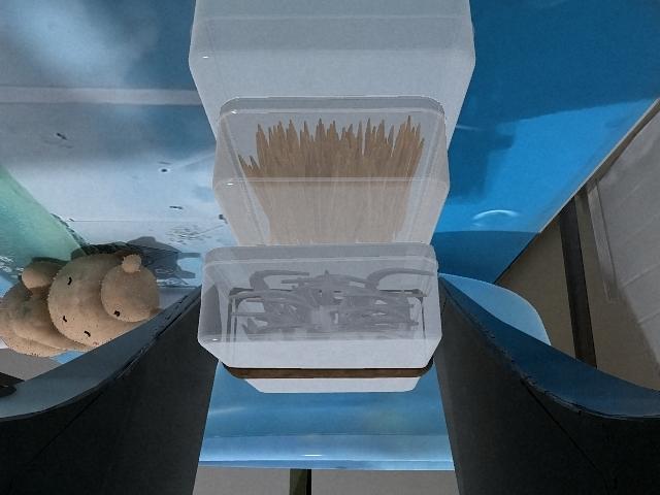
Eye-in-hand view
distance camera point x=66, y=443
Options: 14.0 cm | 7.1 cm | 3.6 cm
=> 7.1 cm
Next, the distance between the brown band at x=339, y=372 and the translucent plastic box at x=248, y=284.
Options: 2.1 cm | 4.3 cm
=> 4.3 cm
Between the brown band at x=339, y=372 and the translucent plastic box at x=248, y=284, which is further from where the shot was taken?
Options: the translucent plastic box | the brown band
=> the brown band
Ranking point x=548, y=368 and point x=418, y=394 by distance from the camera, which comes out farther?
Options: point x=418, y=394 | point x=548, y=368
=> point x=418, y=394
